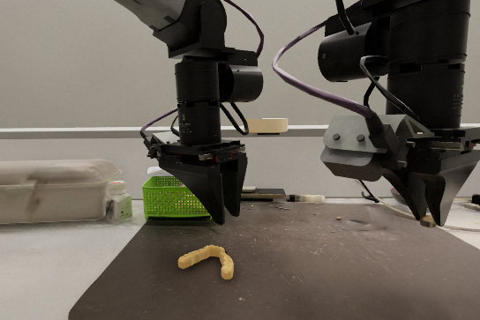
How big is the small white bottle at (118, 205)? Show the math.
Actual span ≈ 4.9 cm
Edge pixels: (117, 193), (120, 221)
Span in pixels = √((120 - 117)² + (221 - 193)²) = 28 px
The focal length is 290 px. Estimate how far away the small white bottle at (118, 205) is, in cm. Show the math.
Depth = focal length × actual span / span in pixels = 290 × 4.9 / 28 = 50.8 cm
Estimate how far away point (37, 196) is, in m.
0.52
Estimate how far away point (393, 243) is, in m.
0.42
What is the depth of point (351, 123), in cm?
23.6
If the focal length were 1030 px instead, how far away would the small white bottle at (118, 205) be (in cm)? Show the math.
Depth = focal length × actual span / span in pixels = 1030 × 4.9 / 28 = 180.2 cm
